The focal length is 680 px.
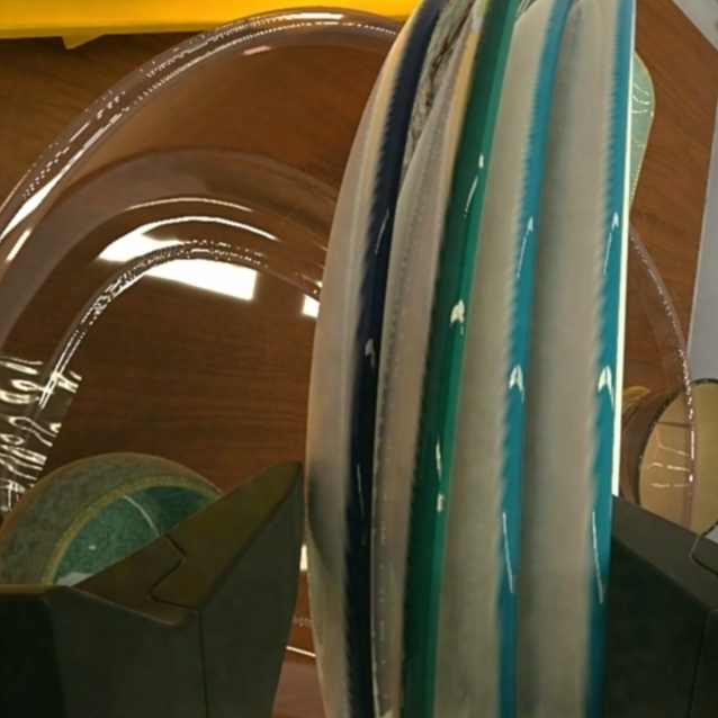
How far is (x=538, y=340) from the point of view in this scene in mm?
81

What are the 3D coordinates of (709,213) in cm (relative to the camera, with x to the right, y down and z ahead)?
(42.1, -17.5, 82.3)

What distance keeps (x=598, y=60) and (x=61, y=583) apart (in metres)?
0.32

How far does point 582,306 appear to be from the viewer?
0.251 ft

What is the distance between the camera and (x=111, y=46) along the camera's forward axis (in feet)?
1.12

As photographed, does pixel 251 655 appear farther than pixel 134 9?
No

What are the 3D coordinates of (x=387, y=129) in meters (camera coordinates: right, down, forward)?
(0.004, -0.034, 0.103)

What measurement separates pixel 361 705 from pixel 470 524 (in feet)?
0.12

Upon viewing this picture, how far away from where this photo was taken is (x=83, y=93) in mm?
334

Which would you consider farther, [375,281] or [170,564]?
[375,281]

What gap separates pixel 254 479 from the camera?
9.7cm

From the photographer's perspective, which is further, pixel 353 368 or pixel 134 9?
pixel 134 9

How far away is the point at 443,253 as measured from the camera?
7.8cm

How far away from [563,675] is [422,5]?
0.11 m

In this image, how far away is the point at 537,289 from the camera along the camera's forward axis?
83 mm

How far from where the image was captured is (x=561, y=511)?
0.246 ft

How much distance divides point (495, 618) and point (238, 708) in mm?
30

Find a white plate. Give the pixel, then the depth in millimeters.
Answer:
(373, 190), 99 millimeters
